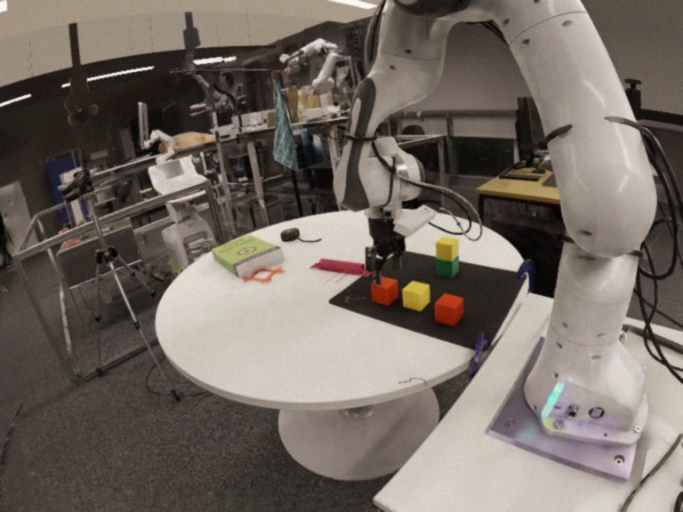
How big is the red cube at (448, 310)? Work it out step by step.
True size ≈ 6.7 cm
Opposite edges: (445, 324), (452, 295)
Size in pixels = √((452 − 445)² + (324 − 295)²) = 30 px
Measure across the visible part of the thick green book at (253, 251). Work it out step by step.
True size ≈ 19.9 cm
Opposite edges: (221, 265), (272, 244)
Size in pixels = √((272 − 221)² + (265 − 244)²) = 55 px
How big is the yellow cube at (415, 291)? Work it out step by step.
True size ≈ 6.9 cm
Opposite edges: (415, 282), (415, 310)
Size in pixels = 310 − 282 = 28 px
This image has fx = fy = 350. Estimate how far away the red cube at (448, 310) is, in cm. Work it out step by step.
Depth = focal length × true size / size in pixels = 350 × 6.7 / 30 = 78.2 cm
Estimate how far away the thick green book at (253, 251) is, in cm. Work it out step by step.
Depth = focal length × true size / size in pixels = 350 × 19.9 / 55 = 126.6 cm
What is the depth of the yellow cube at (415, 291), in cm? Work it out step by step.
Depth = focal length × true size / size in pixels = 350 × 6.9 / 28 = 86.2 cm
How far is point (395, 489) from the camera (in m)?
0.39
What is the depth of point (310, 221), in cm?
158.1
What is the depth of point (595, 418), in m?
0.37
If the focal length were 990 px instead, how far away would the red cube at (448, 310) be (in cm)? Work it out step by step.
Depth = focal length × true size / size in pixels = 990 × 6.7 / 30 = 221.1 cm
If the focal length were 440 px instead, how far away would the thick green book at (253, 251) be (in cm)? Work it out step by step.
Depth = focal length × true size / size in pixels = 440 × 19.9 / 55 = 159.2 cm
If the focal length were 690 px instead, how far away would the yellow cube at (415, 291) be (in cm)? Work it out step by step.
Depth = focal length × true size / size in pixels = 690 × 6.9 / 28 = 170.0 cm
